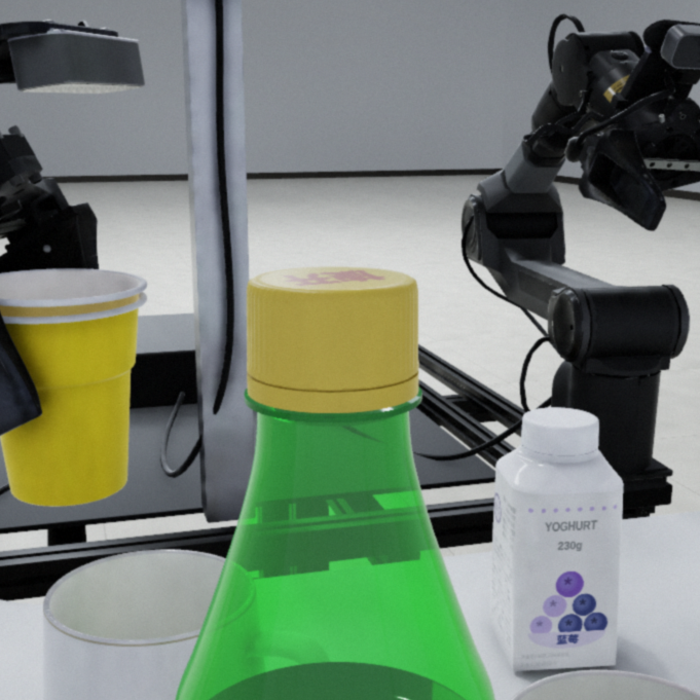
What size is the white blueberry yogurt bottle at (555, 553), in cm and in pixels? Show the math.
Real span: about 10.7 cm
Endpoints: (551, 668), (560, 462)
Span in the image = sqrt((560 - 551)^2 + (668 - 462)^2) = 206 px
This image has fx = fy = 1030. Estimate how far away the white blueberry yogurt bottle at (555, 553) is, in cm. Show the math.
Depth = focal length * real span / span in the image = 1030 * 10.7 / 206 = 53.5 cm
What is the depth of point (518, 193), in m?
1.042
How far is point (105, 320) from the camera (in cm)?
40.3
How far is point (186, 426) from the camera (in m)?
1.130
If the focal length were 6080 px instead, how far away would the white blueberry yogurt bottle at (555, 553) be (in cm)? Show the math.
Depth = focal length * real span / span in the image = 6080 * 10.7 / 206 = 315.8 cm
